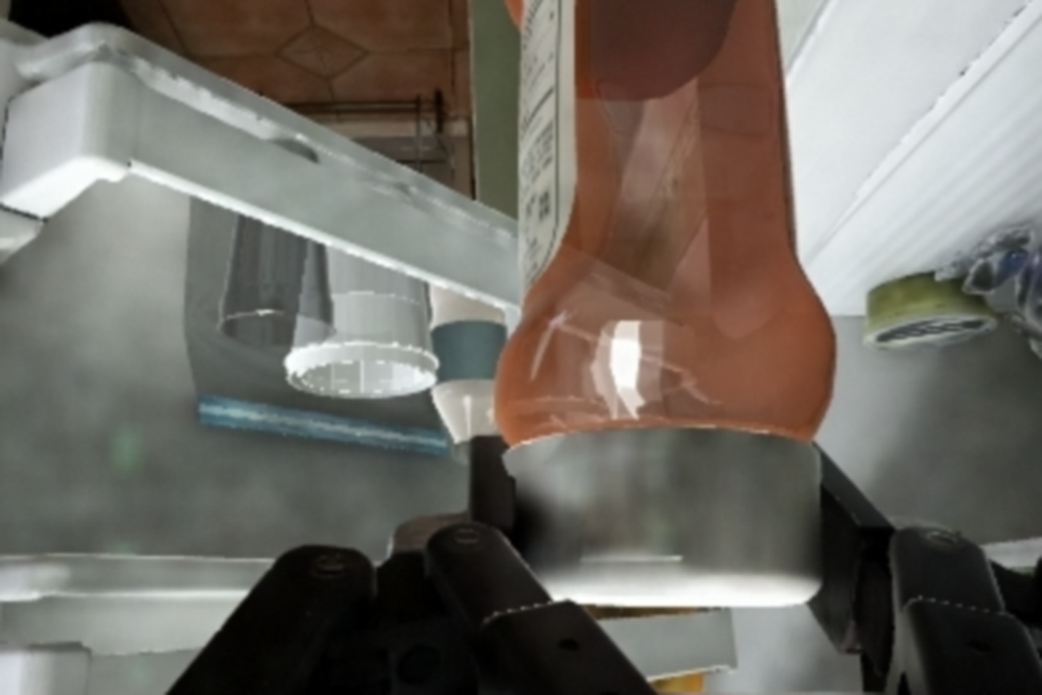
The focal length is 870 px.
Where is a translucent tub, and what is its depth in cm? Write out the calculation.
Position in the image: (321, 378)
Opposite edges: (299, 376), (424, 376)
Size in pixels = 424 - 299 = 125 px
Physical size: about 7.8 cm
Depth = focal length * physical size / size in pixels = 870 * 7.8 / 125 = 54.3 cm
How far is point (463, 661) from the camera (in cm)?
11.7
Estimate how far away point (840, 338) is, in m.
0.918
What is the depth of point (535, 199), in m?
0.151
